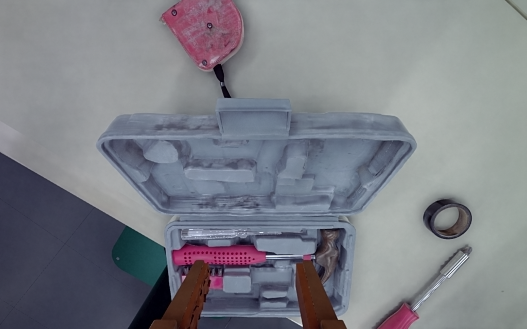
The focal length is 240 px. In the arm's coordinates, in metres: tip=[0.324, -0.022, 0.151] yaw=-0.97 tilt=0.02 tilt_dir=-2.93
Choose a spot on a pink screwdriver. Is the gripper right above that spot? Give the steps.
Pink screwdriver: at (406, 312)
Going straight down, the gripper lands at: (259, 187)
Error right in the picture ≈ 0.169 m
Error up in the picture ≈ -0.160 m
Picture right, in the arm's axes = (cos(yaw), sin(yaw)) = (cos(-0.97), sin(-0.97)) = (0.565, -0.825)
Picture up, in the arm's axes = (-sin(yaw), cos(yaw)) = (0.825, 0.565)
Move = error right × picture right + error up × picture up = 0.169 × (0.565, -0.825) + (-0.160) × (0.825, 0.565) = (-0.037, -0.230) m
Goal = tip + move = (0.324, -0.022) + (-0.037, -0.230) = (0.287, -0.252) m
Distance to move = √((-0.037)² + (-0.230)²) = 0.233 m
Lined up (within 0.02 m)? 0.233 ≥ 0.02, so no
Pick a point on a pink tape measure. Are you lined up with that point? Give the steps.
Pink tape measure: at (218, 42)
Going straight down, the gripper lands at: (259, 187)
Error right in the picture ≈ -0.034 m
Error up in the picture ≈ 0.127 m
Picture right, in the arm's axes = (cos(yaw), sin(yaw)) = (cos(-0.97), sin(-0.97)) = (0.565, -0.825)
Picture up, in the arm's axes = (-sin(yaw), cos(yaw)) = (0.825, 0.565)
Move = error right × picture right + error up × picture up = -0.034 × (0.565, -0.825) + 0.127 × (0.825, 0.565) = (0.086, 0.100) m
Goal = tip + move = (0.324, -0.022) + (0.086, 0.100) = (0.410, 0.078) m
Distance to move = √(0.086² + 0.100²) = 0.132 m
Lined up (within 0.02 m)? 0.132 ≥ 0.02, so no
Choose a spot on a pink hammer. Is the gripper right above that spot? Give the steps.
Pink hammer: at (326, 253)
Going straight down, the gripper lands at: (259, 187)
Error right in the picture ≈ 0.069 m
Error up in the picture ≈ -0.076 m
Picture right, in the arm's axes = (cos(yaw), sin(yaw)) = (cos(-0.97), sin(-0.97)) = (0.565, -0.825)
Picture up, in the arm's axes = (-sin(yaw), cos(yaw)) = (0.825, 0.565)
Move = error right × picture right + error up × picture up = 0.069 × (0.565, -0.825) + (-0.076) × (0.825, 0.565) = (-0.024, -0.100) m
Goal = tip + move = (0.324, -0.022) + (-0.024, -0.100) = (0.300, -0.122) m
Distance to move = √((-0.024)² + (-0.100)²) = 0.103 m
Lined up (within 0.02 m)? 0.103 ≥ 0.02, so no
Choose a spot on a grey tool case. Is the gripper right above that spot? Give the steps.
Grey tool case: at (331, 154)
Going straight down, the gripper lands at: (259, 187)
Error right in the picture ≈ 0.056 m
Error up in the picture ≈ 0.039 m
Picture right, in the arm's axes = (cos(yaw), sin(yaw)) = (cos(-0.97), sin(-0.97)) = (0.565, -0.825)
Picture up, in the arm's axes = (-sin(yaw), cos(yaw)) = (0.825, 0.565)
Move = error right × picture right + error up × picture up = 0.056 × (0.565, -0.825) + 0.039 × (0.825, 0.565) = (0.064, -0.024) m
Goal = tip + move = (0.324, -0.022) + (0.064, -0.024) = (0.388, -0.046) m
Distance to move = √(0.064² + (-0.024)²) = 0.068 m
Lined up (within 0.02 m)? 0.068 ≥ 0.02, so no
